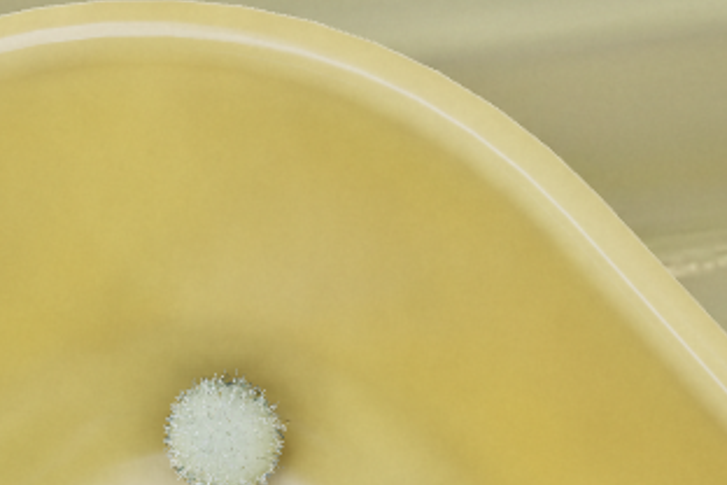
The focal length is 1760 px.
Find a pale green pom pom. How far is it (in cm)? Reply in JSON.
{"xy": [206, 434], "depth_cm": 20.0}
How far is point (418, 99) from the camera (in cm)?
15.5
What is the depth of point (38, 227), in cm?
18.0
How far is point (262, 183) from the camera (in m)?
0.174
